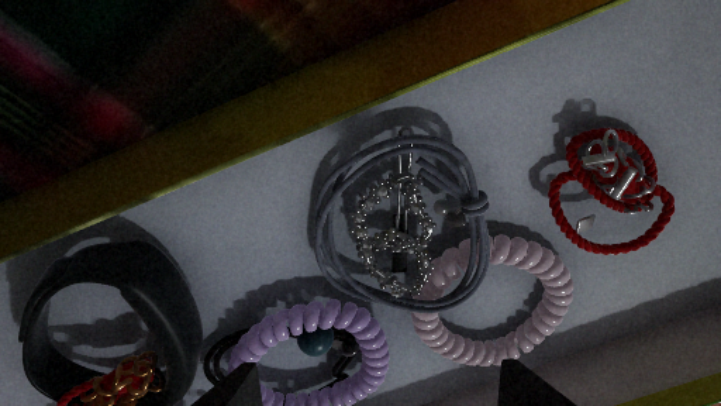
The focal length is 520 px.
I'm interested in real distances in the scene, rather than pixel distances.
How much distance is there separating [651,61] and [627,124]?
0.059 ft

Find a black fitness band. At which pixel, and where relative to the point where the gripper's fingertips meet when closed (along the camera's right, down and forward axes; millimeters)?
[168,326], offset (-57, -4, 35)

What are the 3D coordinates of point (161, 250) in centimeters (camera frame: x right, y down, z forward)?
(-5.7, 1.4, 15.0)

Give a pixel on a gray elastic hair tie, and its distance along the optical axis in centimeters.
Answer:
(471, 209), 13.6 centimeters

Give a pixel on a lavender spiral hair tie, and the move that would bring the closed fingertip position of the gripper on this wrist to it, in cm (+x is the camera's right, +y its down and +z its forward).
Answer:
[365, 337], offset (-0.2, 0.4, 5.5)

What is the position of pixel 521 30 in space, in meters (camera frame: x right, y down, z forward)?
(0.029, -0.031, 0.094)

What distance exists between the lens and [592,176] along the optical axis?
0.462ft

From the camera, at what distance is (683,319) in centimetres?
19.8

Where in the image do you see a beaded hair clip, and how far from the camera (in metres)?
(396, 233), 0.150 metres

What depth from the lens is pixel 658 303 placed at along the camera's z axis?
0.192m

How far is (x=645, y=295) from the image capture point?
0.188m

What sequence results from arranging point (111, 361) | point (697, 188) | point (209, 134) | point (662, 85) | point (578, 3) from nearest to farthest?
point (578, 3), point (209, 134), point (662, 85), point (697, 188), point (111, 361)

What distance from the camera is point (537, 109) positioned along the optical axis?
13.7cm

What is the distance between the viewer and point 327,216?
0.147m

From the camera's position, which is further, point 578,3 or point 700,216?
point 700,216

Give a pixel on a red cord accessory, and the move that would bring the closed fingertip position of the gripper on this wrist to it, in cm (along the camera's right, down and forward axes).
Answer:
[606, 167], offset (5.9, -4.7, 2.3)

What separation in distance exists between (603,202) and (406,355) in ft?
0.303

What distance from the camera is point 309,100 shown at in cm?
10.8

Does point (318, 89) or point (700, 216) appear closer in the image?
point (318, 89)

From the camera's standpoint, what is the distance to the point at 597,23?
12.5 cm

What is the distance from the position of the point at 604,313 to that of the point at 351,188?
0.368 ft

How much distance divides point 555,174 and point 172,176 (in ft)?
0.343
